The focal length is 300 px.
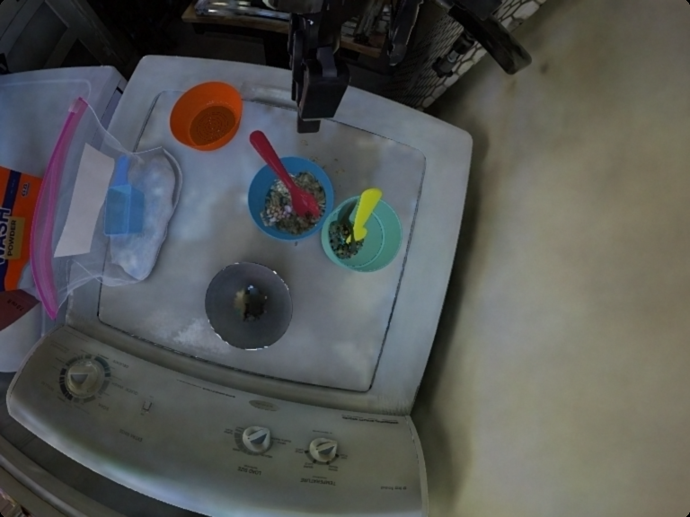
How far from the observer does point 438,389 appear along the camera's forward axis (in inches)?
20.09

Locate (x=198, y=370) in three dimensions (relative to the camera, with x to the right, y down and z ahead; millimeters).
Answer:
(-242, 185, 422)

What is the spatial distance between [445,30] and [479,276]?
0.725 meters

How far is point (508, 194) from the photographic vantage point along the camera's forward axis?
453 millimetres

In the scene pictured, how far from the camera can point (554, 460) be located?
0.713 ft

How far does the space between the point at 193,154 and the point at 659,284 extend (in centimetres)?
63.0

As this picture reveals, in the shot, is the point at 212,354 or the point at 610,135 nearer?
the point at 610,135

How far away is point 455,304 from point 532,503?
1.281 ft

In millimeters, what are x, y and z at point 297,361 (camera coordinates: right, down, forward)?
(-76, 165, 451)

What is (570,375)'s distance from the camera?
24.8cm

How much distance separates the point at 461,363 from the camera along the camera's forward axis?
46.9 cm

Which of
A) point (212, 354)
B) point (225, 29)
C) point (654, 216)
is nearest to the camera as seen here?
point (654, 216)

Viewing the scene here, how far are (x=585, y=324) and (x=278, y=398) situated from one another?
45.5 centimetres

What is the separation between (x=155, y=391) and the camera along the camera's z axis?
0.346 metres

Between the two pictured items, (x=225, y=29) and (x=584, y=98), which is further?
(x=225, y=29)

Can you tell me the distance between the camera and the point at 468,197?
0.589 metres

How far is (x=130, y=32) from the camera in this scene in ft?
2.976

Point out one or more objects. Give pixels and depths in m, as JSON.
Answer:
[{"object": "yellow utensil", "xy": [369, 204], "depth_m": 0.316}, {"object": "red utensil", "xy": [305, 201], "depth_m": 0.428}, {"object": "orange bowl", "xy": [195, 111], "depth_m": 0.415}, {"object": "small washer knob", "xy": [261, 438], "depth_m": 0.338}, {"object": "blue bowl", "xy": [258, 182], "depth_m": 0.405}, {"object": "dark grey bowl", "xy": [240, 310], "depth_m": 0.425}]
